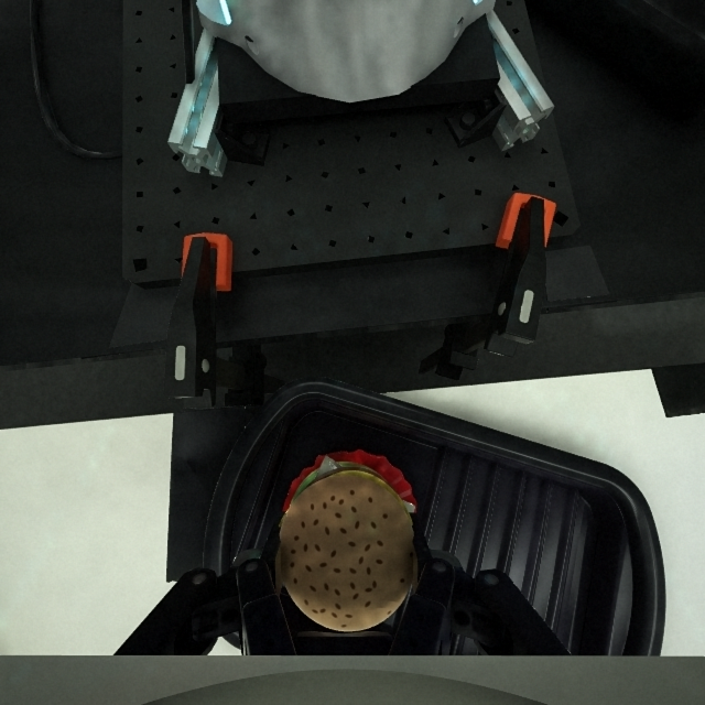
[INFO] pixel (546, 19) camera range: 250 mm
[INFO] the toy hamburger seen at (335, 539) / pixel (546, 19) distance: 392 mm
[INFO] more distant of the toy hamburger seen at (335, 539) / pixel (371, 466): Pixel (371, 466)
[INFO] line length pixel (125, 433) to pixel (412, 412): 197 mm
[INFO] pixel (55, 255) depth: 225 mm
